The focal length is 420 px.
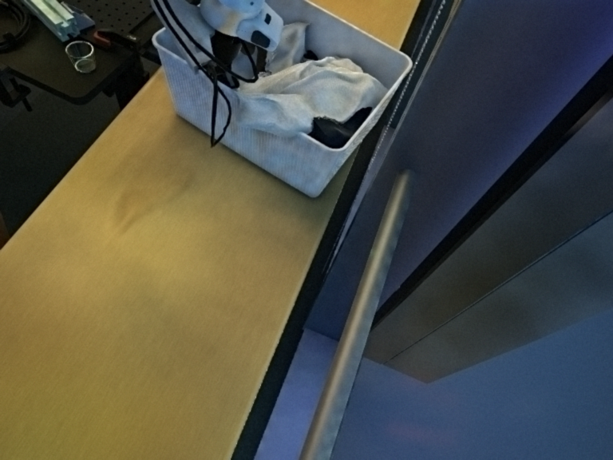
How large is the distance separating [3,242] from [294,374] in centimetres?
86.4

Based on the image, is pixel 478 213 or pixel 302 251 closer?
pixel 478 213

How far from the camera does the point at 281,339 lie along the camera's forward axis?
1403 millimetres

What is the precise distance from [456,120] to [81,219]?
60.7 cm

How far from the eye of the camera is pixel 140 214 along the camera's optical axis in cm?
72.2

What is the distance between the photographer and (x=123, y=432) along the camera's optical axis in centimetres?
56.3

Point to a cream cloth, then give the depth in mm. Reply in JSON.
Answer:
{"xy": [338, 77], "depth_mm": 697}

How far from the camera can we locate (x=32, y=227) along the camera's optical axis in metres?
0.683

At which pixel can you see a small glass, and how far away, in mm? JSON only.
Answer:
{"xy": [82, 63], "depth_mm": 802}

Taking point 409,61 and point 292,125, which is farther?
point 409,61

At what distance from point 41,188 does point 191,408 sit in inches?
52.23

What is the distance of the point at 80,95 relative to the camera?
2.620ft

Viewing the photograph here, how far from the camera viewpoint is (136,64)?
0.882m

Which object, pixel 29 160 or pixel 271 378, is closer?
pixel 271 378

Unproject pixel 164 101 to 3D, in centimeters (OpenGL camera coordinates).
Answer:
(-29.1, 26.3, -85.2)

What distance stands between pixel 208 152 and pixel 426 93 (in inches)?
17.61

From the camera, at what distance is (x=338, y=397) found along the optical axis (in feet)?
1.500

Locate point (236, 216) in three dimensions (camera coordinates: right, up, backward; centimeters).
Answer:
(-12.5, 2.4, -74.6)

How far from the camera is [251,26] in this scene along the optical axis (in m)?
0.632
